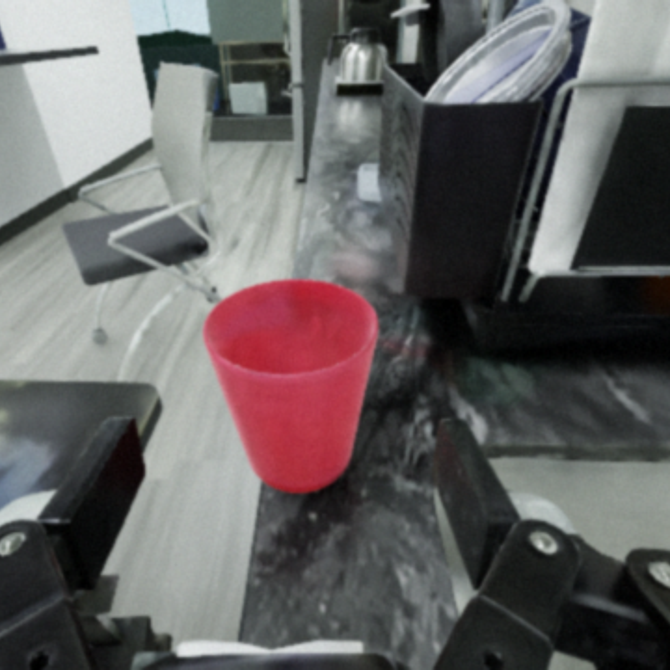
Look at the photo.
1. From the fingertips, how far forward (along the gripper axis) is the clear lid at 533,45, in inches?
about 6.5 inches
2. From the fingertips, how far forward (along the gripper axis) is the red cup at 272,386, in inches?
about 1.0 inches
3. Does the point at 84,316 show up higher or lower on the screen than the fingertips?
higher
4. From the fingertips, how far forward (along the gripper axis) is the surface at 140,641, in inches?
about 1.3 inches
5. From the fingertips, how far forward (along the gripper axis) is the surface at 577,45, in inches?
about 6.7 inches
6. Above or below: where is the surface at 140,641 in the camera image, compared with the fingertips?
below
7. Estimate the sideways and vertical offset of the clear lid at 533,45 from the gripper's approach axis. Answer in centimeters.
right: 12.9 centimeters, up: 12.5 centimeters
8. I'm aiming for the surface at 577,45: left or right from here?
right
